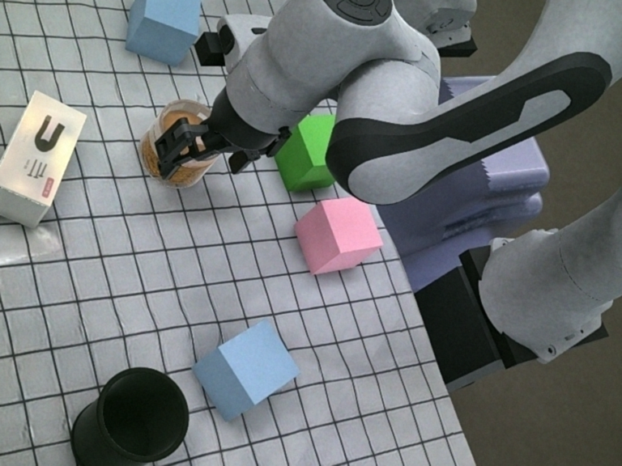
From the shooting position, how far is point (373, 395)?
1.077m

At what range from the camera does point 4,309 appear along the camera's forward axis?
35.20 inches

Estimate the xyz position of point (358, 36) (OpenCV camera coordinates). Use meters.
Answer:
(0.041, -0.170, 0.772)

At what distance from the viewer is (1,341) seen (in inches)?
34.60

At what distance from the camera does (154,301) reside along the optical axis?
983 mm

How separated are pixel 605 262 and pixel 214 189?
1.573 ft

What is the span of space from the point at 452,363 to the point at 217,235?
1.386 ft

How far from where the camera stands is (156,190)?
1046 millimetres

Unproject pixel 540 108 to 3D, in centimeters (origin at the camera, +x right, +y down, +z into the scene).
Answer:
(18.8, -10.2, 73.1)

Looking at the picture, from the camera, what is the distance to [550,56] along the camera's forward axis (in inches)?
28.01

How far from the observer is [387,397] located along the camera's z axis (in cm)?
108.7

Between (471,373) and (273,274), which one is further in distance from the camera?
(471,373)

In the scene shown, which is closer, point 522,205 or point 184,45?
point 184,45

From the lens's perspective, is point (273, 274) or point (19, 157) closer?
point (19, 157)

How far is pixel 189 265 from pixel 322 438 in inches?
9.81

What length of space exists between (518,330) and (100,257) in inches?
22.22

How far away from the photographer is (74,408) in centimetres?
88.8

